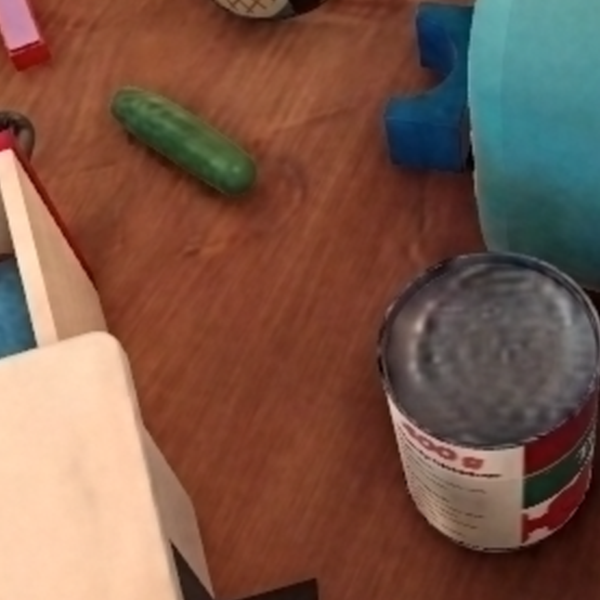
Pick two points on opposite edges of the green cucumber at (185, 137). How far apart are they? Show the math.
Physical size ≈ 2.0 cm
Opposite edges: (170, 160), (199, 117)
Size in pixels = √((199 − 170)² + (160 − 117)²) = 52 px
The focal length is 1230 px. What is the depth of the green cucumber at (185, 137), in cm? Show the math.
Depth = focal length × physical size / size in pixels = 1230 × 2.0 / 52 = 47.3 cm
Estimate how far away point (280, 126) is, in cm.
49.7
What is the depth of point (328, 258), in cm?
46.4
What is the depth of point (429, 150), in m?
0.468
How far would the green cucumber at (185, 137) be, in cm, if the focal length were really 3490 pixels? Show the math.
Depth = focal length × physical size / size in pixels = 3490 × 2.0 / 52 = 134.2 cm
